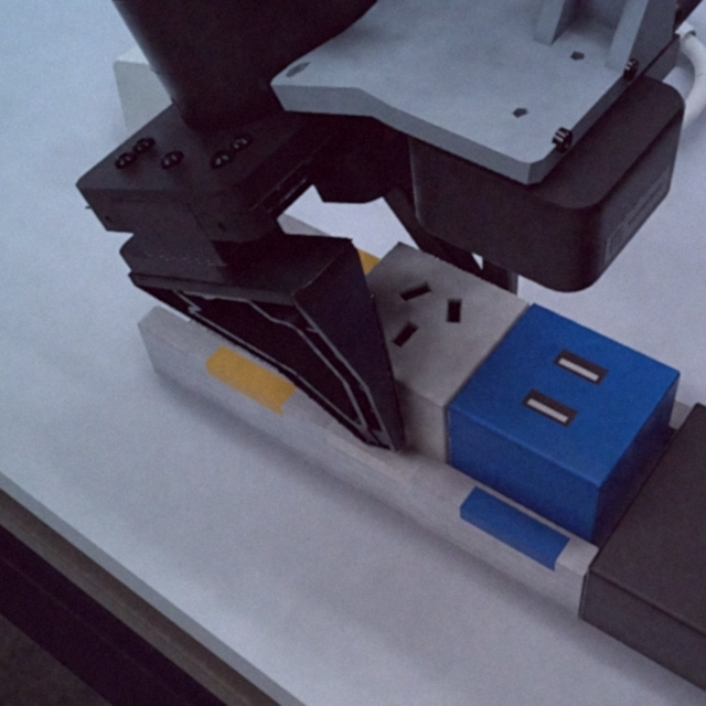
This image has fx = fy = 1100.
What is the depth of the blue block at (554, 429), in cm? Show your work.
True size ≈ 5.1 cm
Opposite edges: (515, 501), (607, 336)
Size in pixels = √((607 - 515)² + (501 - 336)²) = 189 px
Depth = focal length · true size / size in pixels = 1100 · 5.1 / 189 = 29.7 cm
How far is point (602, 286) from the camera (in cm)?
38.2
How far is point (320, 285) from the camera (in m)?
0.237
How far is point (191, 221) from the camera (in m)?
0.236
